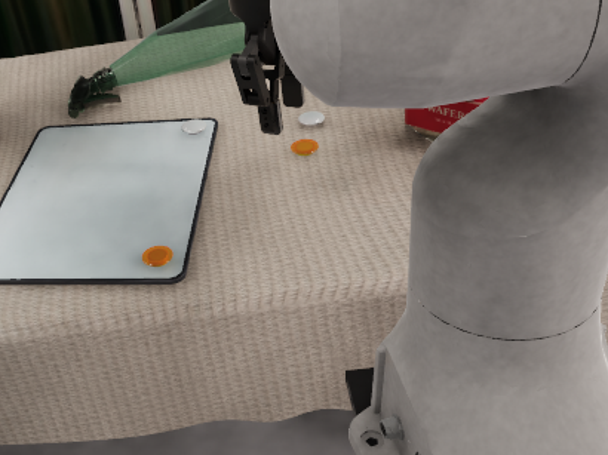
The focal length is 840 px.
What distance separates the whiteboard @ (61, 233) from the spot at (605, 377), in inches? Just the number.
20.7
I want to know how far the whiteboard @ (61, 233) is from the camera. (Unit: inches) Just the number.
33.1
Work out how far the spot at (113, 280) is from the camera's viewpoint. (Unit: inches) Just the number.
30.5
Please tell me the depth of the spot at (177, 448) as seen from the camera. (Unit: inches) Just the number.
59.5
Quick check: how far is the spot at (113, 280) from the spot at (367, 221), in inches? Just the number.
9.9
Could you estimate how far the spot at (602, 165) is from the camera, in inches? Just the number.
17.4
